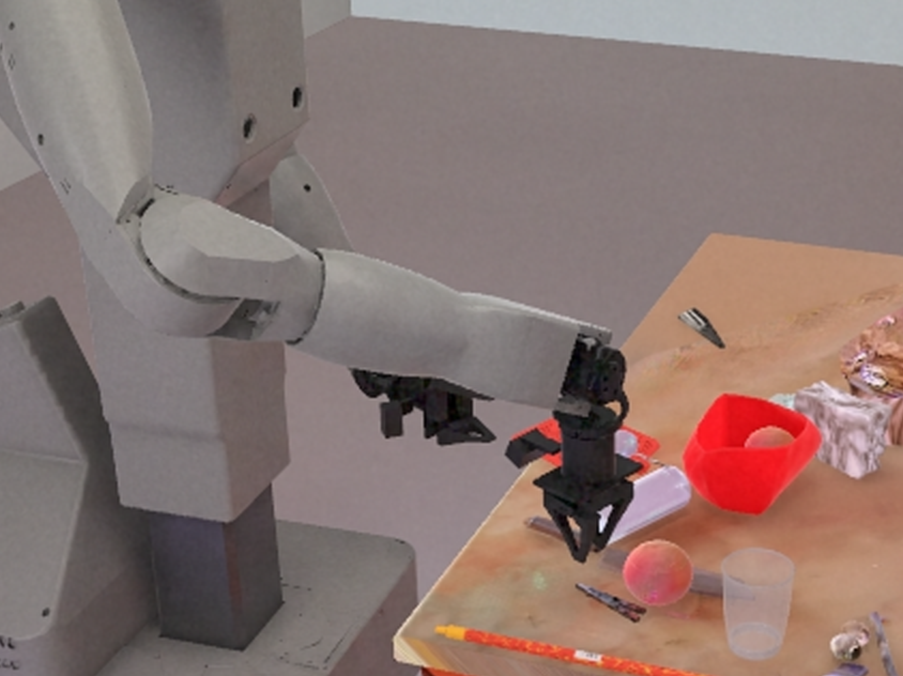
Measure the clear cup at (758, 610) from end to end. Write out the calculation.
Physical size ≈ 11.6 cm
Opposite edges: (758, 548), (758, 660)
Apparent size = 660 - 548 = 112 px
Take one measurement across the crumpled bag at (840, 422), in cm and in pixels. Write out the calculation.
Physical size ≈ 9.2 cm
Opposite edges: (826, 463), (850, 395)
Apparent size = √((850 - 826)² + (463 - 395)²) = 72 px
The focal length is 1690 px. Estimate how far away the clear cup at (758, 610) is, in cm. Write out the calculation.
Distance = focal length · physical size / apparent size = 1690 · 11.6 / 112 = 175.0 cm
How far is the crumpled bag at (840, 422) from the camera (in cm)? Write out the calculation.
Distance = focal length · physical size / apparent size = 1690 · 9.2 / 72 = 215.9 cm
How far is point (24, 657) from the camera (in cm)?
201.2
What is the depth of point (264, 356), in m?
2.08
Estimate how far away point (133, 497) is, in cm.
207.5
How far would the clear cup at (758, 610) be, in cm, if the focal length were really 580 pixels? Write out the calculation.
Distance = focal length · physical size / apparent size = 580 · 11.6 / 112 = 60.1 cm
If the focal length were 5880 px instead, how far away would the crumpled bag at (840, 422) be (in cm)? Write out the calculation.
Distance = focal length · physical size / apparent size = 5880 · 9.2 / 72 = 751.3 cm
